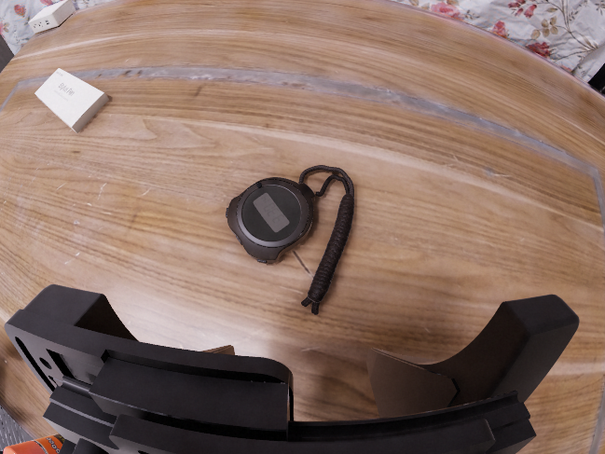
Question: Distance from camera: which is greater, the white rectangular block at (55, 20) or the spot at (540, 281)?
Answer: The white rectangular block at (55, 20), by depth.

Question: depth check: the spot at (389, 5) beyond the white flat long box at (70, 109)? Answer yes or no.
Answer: Yes.

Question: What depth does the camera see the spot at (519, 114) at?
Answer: The spot at (519, 114) sits about 288 mm away.

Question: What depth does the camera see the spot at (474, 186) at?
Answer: Maybe 250 mm.

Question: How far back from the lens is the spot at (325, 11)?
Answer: About 355 mm.

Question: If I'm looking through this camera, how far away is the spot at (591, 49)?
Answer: The spot at (591, 49) sits about 281 mm away.

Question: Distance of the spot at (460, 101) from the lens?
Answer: The depth is 290 mm.

